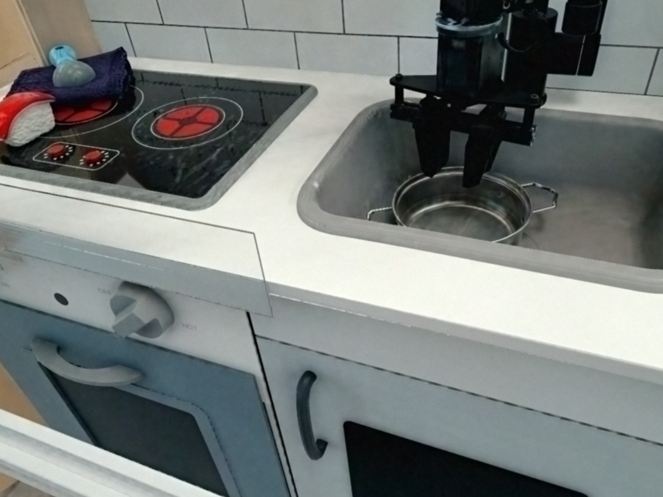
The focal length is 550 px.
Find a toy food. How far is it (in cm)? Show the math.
Location: (7, 125)
Endpoints: (21, 92), (21, 145)
Size in pixels = 145 - 92 = 53 px
Real size ≈ 4.3 cm
Distance = focal length × real size / size in pixels = 550 × 4.3 / 53 = 44.6 cm
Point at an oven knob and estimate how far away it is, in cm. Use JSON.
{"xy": [150, 309], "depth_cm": 36.4}
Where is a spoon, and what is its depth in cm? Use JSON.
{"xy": [60, 55], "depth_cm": 52.3}
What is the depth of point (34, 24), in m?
0.531
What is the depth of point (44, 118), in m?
0.451
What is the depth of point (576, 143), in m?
0.404
